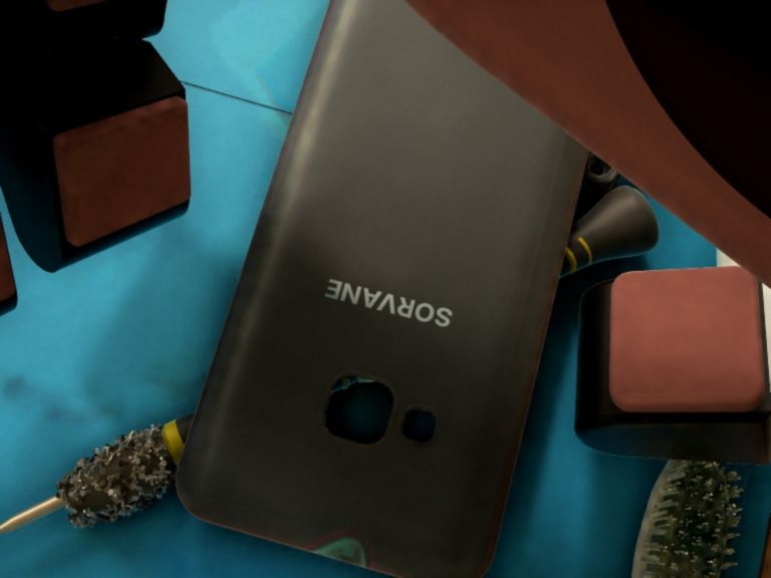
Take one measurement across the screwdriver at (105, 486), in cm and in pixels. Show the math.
Actual size ≈ 1.2 cm
Edges: (90, 457), (121, 515)
Size in the image = √((121 − 90)² + (515 − 457)²) = 66 px
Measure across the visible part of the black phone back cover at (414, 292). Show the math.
Actual size ≈ 5.3 cm
Edges: (250, 245), (546, 331)
Size in the image = √((546 − 250)² + (331 − 245)²) = 308 px
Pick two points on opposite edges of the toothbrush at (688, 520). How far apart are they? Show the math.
Actual size ≈ 1.5 cm
Edges: (643, 516), (735, 526)
Size in the image = √((735 − 643)² + (526 − 516)²) = 93 px
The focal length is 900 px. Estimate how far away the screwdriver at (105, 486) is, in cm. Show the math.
Depth = focal length × actual size ÷ size in the image = 900 × 1.2 ÷ 66 = 16.4 cm
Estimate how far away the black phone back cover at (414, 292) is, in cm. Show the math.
Depth = focal length × actual size ÷ size in the image = 900 × 5.3 ÷ 308 = 15.5 cm
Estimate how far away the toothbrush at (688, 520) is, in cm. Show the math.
Depth = focal length × actual size ÷ size in the image = 900 × 1.5 ÷ 93 = 14.5 cm
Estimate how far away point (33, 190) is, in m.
0.139
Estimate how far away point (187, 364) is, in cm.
16.8
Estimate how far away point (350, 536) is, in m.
0.144
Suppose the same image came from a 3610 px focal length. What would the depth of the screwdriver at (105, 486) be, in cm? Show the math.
Depth = focal length × actual size ÷ size in the image = 3610 × 1.2 ÷ 66 = 65.6 cm
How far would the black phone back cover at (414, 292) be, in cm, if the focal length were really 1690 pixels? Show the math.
Depth = focal length × actual size ÷ size in the image = 1690 × 5.3 ÷ 308 = 29.1 cm
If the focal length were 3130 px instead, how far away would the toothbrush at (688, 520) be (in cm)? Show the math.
Depth = focal length × actual size ÷ size in the image = 3130 × 1.5 ÷ 93 = 50.5 cm
